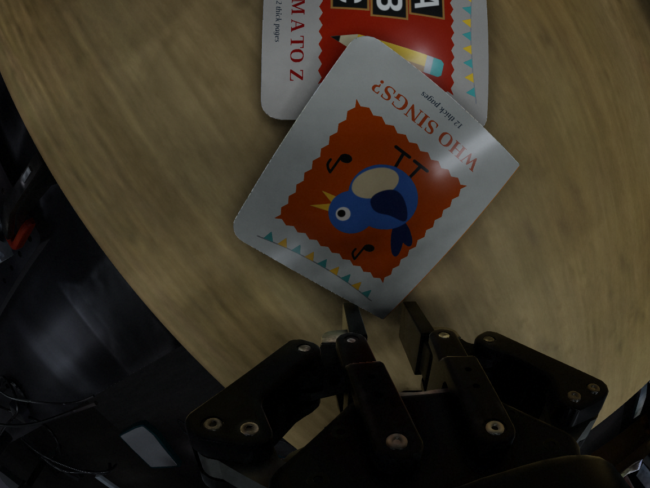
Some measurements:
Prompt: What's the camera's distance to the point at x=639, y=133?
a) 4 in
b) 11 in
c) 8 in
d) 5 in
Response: d) 5 in

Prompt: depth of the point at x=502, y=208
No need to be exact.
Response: 6 in

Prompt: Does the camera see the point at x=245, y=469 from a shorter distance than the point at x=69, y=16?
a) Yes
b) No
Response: a) Yes

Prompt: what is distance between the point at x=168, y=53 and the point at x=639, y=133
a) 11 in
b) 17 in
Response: a) 11 in

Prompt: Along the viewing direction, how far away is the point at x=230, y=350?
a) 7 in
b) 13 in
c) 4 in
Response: a) 7 in

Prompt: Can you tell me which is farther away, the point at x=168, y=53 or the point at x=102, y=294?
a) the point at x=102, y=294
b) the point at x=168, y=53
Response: a) the point at x=102, y=294

